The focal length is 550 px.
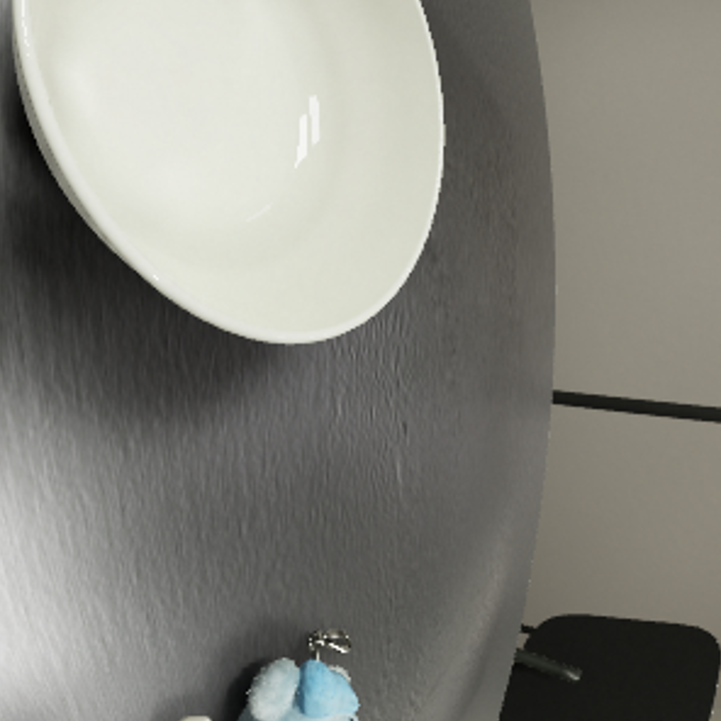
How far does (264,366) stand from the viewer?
0.596 feet

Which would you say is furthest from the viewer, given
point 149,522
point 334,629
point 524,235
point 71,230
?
point 524,235

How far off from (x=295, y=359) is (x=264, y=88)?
3.69 inches

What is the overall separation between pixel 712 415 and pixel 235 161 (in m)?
0.540

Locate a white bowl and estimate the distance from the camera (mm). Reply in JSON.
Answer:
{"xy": [227, 98], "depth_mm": 145}

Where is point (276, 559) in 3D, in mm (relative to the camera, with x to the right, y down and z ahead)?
(-30, 75, 197)

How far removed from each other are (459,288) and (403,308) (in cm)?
6.5

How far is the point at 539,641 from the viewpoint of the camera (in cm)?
134.4

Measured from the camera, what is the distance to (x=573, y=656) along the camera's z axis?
4.111 ft

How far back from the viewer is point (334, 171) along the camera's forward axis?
0.551ft

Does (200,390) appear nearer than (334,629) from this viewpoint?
Yes

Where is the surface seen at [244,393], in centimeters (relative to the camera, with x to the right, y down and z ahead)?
(-3.7, 1.1, 17.5)

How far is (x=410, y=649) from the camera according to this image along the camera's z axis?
313 millimetres

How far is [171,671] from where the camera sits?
15.8cm

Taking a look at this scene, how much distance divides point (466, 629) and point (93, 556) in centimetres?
34.8

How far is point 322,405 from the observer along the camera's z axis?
21.0 cm

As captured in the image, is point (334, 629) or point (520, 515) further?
point (520, 515)

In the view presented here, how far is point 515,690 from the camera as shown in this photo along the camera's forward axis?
1.210 metres
